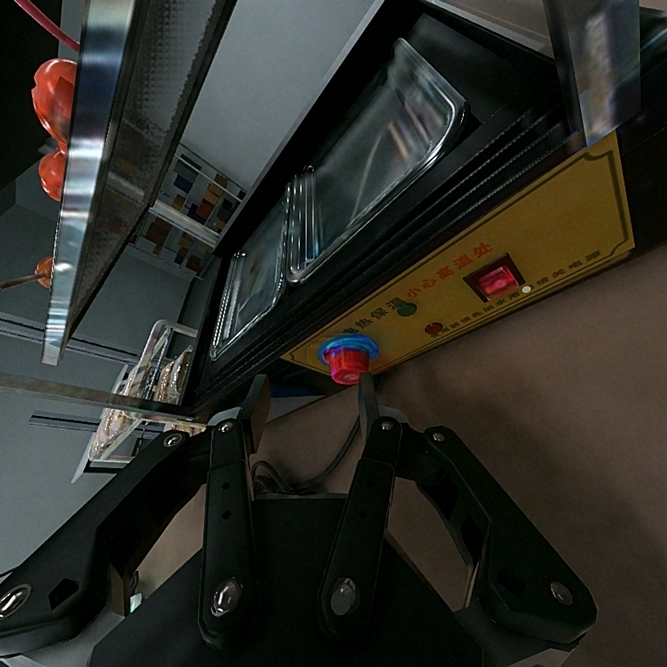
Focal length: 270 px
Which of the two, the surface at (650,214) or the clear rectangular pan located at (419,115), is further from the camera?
the clear rectangular pan located at (419,115)
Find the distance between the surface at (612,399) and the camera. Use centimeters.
roughly 15.6 cm
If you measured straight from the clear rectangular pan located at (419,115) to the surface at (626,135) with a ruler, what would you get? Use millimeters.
roughly 153 mm
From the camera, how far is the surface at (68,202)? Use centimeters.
roughly 14.2 cm
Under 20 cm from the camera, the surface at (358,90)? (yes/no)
no
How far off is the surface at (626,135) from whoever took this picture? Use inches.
roughly 4.2 in
